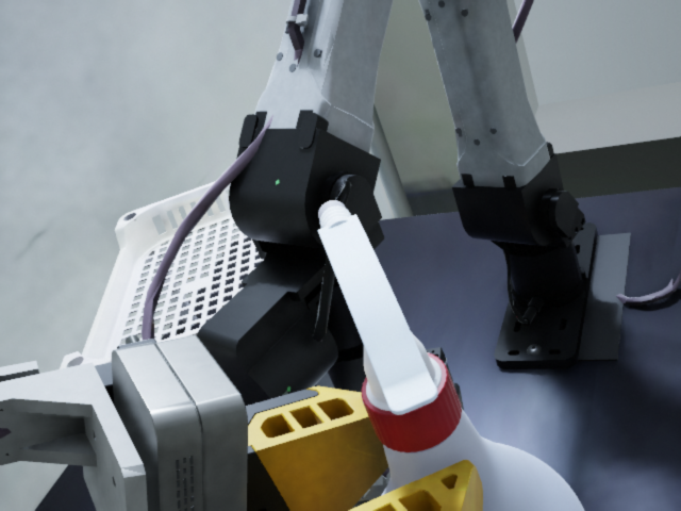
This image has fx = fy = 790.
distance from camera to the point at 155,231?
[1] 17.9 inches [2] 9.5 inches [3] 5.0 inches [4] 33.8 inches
[4] 33.8 inches

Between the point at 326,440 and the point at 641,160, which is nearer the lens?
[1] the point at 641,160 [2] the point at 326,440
[2] the point at 326,440

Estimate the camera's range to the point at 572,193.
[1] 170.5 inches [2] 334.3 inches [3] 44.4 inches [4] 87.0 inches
[4] 87.0 inches

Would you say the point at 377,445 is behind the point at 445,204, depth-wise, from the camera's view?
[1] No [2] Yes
[1] No

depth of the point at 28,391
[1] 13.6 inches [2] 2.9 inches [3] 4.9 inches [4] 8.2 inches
[4] 8.2 inches

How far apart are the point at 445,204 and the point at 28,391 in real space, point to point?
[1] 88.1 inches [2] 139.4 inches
[1] 88.1 inches

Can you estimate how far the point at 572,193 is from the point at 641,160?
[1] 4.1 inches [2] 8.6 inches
[2] 8.6 inches

